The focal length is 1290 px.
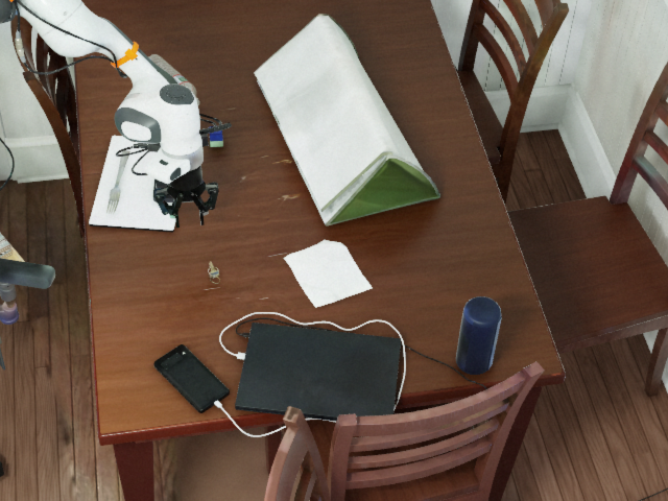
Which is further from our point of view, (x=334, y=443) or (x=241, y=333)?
(x=241, y=333)

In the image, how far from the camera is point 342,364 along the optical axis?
2734 millimetres

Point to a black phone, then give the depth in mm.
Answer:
(194, 382), 2705 mm

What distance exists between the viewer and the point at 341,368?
2.726 metres

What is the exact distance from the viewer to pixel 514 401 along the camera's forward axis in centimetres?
263.5

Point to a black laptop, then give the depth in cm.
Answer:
(353, 385), 269.7 cm

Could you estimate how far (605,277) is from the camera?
132.42 inches

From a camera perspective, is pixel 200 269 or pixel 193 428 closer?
pixel 193 428

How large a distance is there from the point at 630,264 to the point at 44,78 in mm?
1594

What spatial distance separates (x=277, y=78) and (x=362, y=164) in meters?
0.434

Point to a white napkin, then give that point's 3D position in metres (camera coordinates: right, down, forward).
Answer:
(335, 278), at (0.004, 0.063, 2.920)

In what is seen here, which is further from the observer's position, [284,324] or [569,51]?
[569,51]

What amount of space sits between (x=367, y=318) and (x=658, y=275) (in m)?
0.941

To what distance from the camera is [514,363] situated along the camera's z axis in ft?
9.116

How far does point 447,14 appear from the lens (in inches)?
155.56

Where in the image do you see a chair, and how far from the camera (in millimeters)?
(580,293), 3324 millimeters

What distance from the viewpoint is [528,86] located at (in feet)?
11.367

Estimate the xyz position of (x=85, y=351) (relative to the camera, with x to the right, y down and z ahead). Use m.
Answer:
(-0.716, 0.290, 3.704)

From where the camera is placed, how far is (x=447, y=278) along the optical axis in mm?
2932

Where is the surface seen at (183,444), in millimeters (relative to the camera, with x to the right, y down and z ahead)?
(-411, 528, 3509)

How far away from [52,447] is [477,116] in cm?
152.0

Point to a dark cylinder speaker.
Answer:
(474, 356)
